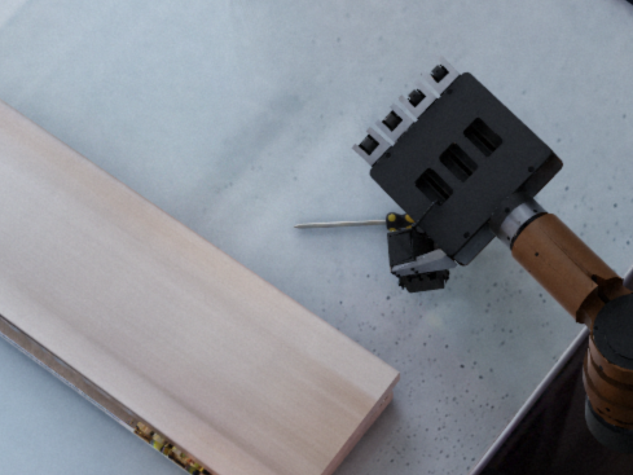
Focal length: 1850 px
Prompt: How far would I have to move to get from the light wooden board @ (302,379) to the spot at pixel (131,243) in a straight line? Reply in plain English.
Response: ~0.21m

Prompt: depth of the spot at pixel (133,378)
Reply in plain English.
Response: It's roughly 1.64m from the lens.

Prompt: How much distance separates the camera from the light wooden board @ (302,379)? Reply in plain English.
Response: About 1.63m.

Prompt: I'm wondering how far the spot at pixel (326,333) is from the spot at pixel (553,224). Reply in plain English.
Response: It's about 0.24m.

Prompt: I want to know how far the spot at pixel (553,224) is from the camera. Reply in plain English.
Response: 1.53m or so.

